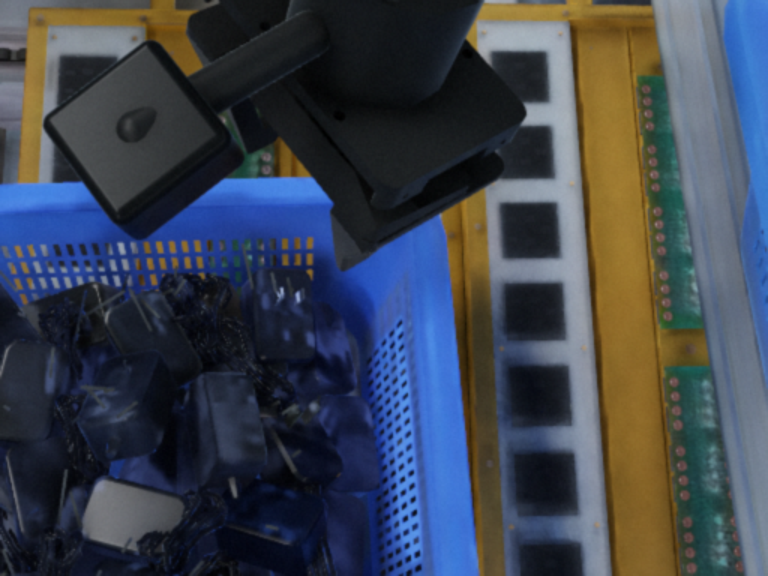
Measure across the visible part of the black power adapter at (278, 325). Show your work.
True size: about 5.9 cm
Edge pixels: (274, 267), (282, 362)
Size in pixels = sqrt((282 - 274)^2 + (362 - 267)^2) = 95 px
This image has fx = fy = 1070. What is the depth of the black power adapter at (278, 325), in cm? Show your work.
Depth = focal length * true size / size in pixels = 1070 * 5.9 / 95 = 66.5 cm
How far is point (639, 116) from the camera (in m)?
0.77
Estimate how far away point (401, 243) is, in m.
0.63
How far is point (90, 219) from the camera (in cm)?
60.7
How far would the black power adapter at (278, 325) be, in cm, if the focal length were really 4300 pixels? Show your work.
Depth = focal length * true size / size in pixels = 4300 * 5.9 / 95 = 267.1 cm
